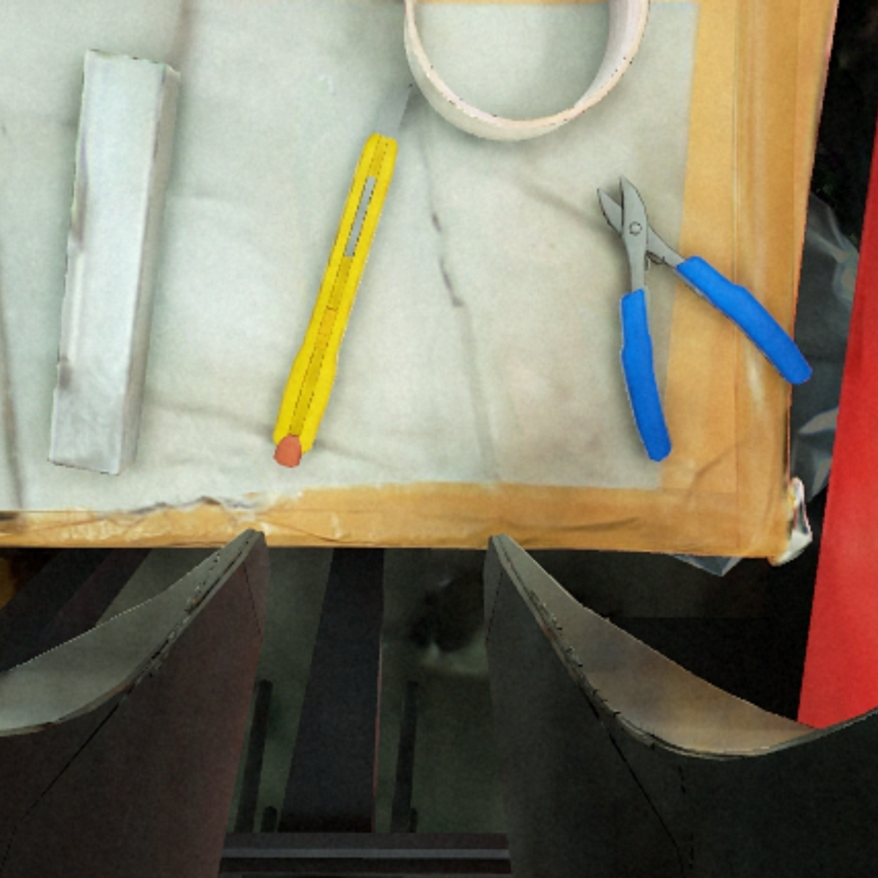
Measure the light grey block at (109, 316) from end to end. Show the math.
True span ≈ 16.9 cm
Edge pixels: (95, 471), (133, 57)
Apparent span = √((133 − 95)² + (471 − 57)²) = 416 px
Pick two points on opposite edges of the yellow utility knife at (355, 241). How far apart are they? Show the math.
True span ≈ 15.4 cm
Edge pixels: (293, 434), (406, 86)
Apparent span = √((406 − 293)² + (434 − 86)²) = 366 px
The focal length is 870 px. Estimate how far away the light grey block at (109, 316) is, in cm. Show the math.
Distance = focal length × true span ÷ apparent span = 870 × 16.9 ÷ 416 = 35.3 cm
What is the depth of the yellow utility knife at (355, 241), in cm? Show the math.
Distance = focal length × true span ÷ apparent span = 870 × 15.4 ÷ 366 = 36.6 cm
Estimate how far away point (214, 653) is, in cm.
11.2
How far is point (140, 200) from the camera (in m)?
0.348
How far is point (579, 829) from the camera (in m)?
0.083
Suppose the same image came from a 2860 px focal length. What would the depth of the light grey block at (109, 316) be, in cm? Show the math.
Distance = focal length × true span ÷ apparent span = 2860 × 16.9 ÷ 416 = 116.2 cm
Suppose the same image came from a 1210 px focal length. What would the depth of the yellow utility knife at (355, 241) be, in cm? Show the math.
Distance = focal length × true span ÷ apparent span = 1210 × 15.4 ÷ 366 = 50.9 cm
